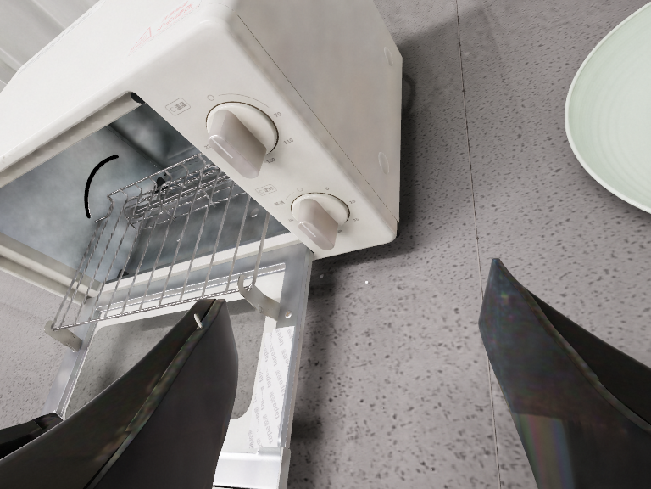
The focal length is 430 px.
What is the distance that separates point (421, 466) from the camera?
23.8cm

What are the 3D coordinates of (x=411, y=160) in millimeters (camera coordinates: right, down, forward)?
(72, -71, 365)

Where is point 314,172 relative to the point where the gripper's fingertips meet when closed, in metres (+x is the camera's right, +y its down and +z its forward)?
(-0.014, -0.058, 0.124)

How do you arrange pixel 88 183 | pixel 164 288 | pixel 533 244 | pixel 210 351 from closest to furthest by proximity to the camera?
1. pixel 210 351
2. pixel 533 244
3. pixel 164 288
4. pixel 88 183

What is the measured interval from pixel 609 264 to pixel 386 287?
5.32 inches

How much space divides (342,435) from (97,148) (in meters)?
0.410

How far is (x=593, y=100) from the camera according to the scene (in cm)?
28.1

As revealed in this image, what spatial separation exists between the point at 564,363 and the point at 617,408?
0.015 metres

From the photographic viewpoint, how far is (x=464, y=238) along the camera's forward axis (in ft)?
0.975

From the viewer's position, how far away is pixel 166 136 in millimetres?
528

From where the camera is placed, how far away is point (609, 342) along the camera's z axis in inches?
8.65

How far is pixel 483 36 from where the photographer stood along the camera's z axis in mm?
396

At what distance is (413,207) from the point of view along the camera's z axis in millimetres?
337

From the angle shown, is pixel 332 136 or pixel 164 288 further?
pixel 164 288

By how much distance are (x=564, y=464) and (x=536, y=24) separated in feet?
1.275

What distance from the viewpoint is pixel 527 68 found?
0.346 metres

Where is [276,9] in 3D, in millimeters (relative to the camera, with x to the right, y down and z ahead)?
(-24, -115, 214)

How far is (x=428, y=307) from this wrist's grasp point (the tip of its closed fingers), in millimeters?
178

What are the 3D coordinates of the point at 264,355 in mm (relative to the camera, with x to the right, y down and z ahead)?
(-41, 74, 292)

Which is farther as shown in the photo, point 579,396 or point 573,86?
point 573,86

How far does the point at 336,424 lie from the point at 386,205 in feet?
0.474

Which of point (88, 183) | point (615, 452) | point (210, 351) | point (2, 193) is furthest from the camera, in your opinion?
point (88, 183)

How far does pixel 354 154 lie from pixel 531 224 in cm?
12.2

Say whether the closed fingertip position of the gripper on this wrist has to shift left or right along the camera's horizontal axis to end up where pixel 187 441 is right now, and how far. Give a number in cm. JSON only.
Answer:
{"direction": "left", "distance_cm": 3.5}

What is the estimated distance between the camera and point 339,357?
11.92 inches

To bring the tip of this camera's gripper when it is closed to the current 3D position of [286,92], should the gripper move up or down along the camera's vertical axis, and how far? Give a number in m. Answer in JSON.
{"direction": "up", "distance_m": 0.089}

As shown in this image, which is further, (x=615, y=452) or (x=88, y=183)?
(x=88, y=183)
